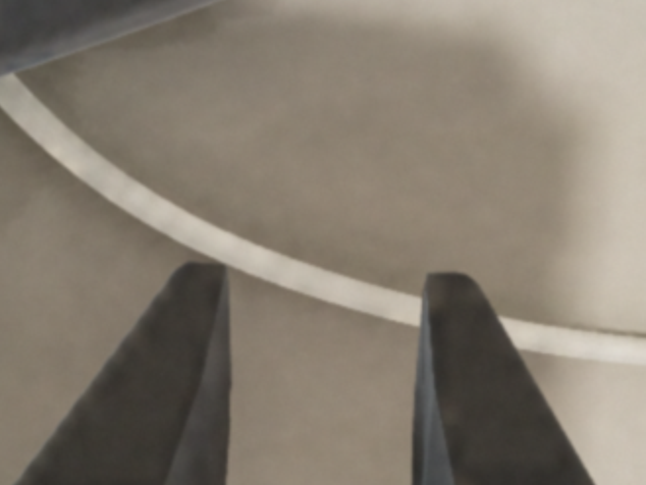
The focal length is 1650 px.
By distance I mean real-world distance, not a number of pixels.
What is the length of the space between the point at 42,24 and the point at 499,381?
0.196 feet

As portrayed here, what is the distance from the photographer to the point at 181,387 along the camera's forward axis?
0.089 m

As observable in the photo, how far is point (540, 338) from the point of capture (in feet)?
0.636

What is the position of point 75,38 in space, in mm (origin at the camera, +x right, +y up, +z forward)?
(-20, 17, 136)

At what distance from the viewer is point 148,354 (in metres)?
0.093

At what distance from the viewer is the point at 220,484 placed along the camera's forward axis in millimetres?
108

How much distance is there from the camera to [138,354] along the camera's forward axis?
0.304 feet

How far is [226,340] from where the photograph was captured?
109 mm

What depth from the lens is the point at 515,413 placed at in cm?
8.7

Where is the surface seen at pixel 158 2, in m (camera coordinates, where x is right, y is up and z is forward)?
(-0.014, 0.020, 0.136)

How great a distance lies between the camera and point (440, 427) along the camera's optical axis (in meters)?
0.087

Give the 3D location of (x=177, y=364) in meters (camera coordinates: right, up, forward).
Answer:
(-0.008, -0.007, 0.092)

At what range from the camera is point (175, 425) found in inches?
3.34
